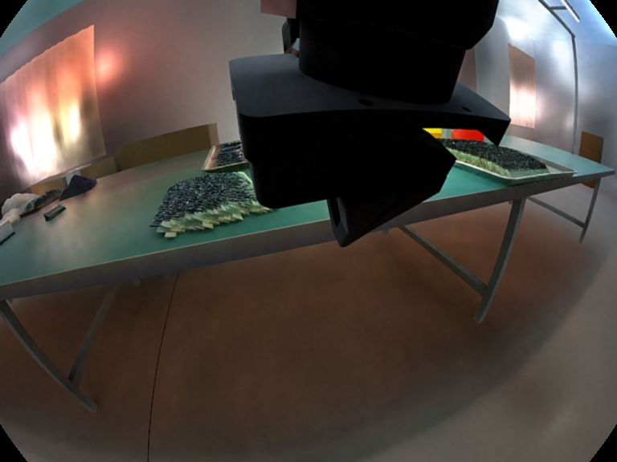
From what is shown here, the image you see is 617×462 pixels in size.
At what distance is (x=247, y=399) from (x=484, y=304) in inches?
42.04

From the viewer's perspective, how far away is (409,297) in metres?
1.19

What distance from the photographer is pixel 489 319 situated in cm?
94.8

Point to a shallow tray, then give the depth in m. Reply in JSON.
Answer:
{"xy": [559, 168], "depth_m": 0.604}

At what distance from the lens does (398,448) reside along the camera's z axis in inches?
21.51

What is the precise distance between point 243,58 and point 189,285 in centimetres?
155.5

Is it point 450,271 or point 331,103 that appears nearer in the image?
point 331,103

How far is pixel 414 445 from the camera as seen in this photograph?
543 mm

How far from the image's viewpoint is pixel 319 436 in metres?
0.62

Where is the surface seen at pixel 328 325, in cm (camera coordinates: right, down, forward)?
(9.0, 43.0, 108.6)

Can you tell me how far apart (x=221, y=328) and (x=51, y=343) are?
1.22 metres

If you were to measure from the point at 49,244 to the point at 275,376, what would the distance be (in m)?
0.87

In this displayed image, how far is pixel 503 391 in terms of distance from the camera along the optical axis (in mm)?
613

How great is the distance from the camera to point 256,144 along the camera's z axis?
5.3 cm

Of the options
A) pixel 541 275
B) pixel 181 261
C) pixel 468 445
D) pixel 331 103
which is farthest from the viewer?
pixel 541 275

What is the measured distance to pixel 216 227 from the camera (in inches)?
13.69

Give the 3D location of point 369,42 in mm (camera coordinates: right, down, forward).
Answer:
(15, -47, 49)

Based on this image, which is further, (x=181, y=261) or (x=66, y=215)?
(x=66, y=215)
